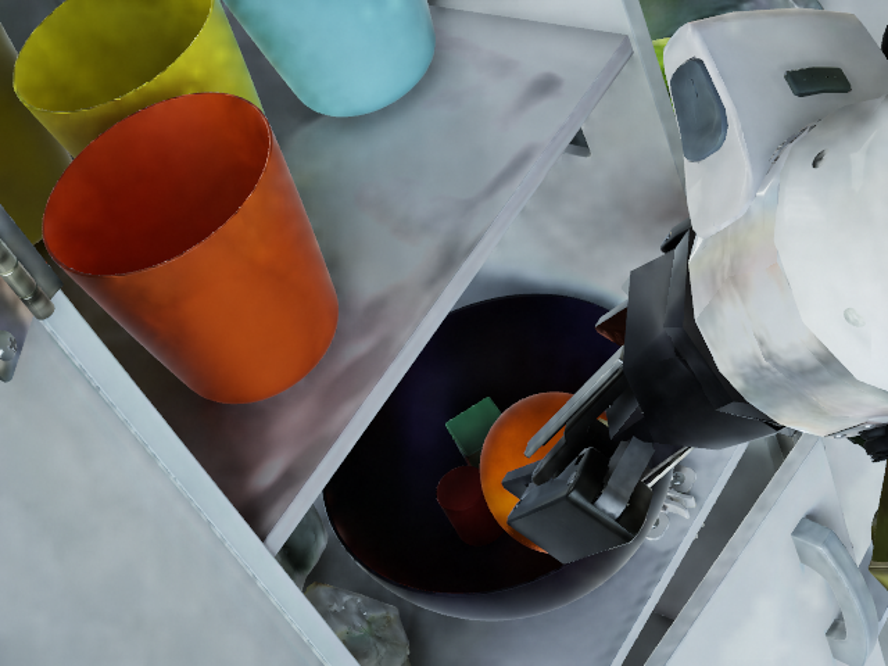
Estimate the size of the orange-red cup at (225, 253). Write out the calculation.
Physical size: about 10.2 cm
Opposite edges: (104, 131), (325, 353)
Size in pixels = sqrt((325 - 104)^2 + (353 - 131)^2) = 313 px
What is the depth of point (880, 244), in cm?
37.3
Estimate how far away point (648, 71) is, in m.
0.582
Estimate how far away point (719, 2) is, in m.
0.833
